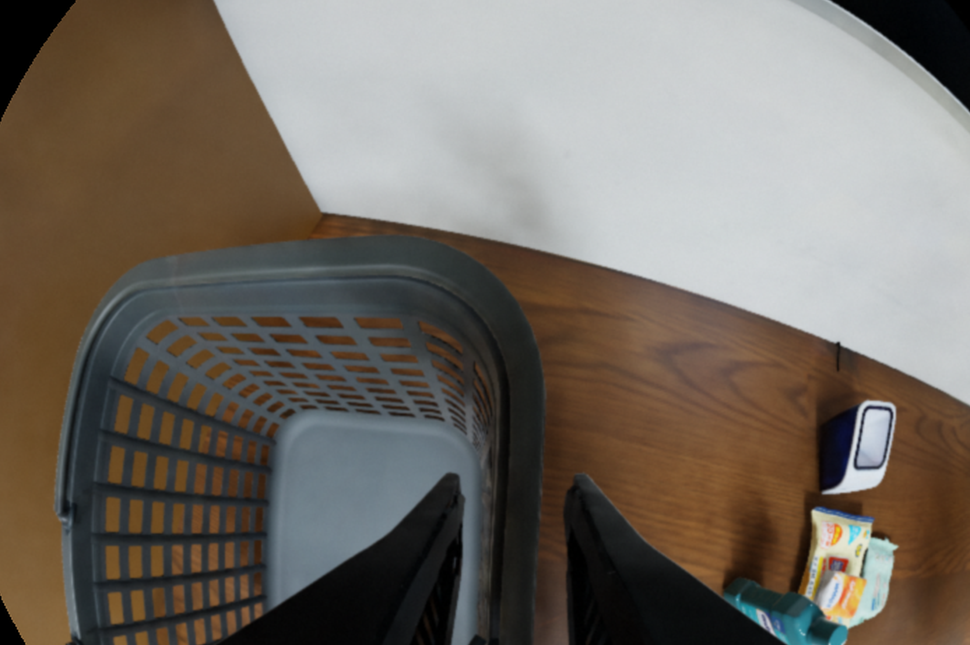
<question>how much further does the gripper need to advance to be level with the grey plastic basket at (334, 475)
(in mm) Number only.</question>
<answer>206</answer>
<question>For the grey plastic basket at (334, 475), what's the left/right correction for the gripper, in mm? Number only. Use signs: + is right.</question>
<answer>-194</answer>
<question>How far does the TCP still need to travel forward to reach the level of the point at (590, 274), in mm? Number only.</question>
<answer>411</answer>
<question>tcp to the point at (182, 102) along the approach axis, how far
(in mm) Number only.</question>
<answer>219</answer>
<question>In the gripper's own frame, what is the left/right and up/down move toward the point at (182, 102), in mm? Number only. Count right and down as positive.</question>
<answer>[-320, -200]</answer>
<question>Tell me whether the point at (590, 274) is left or right of the end effector.</question>
<answer>right</answer>
<question>how much to nudge the hand left or right for the point at (231, 427)
(in mm) Number only. Use signs: + is right.</question>
<answer>-269</answer>
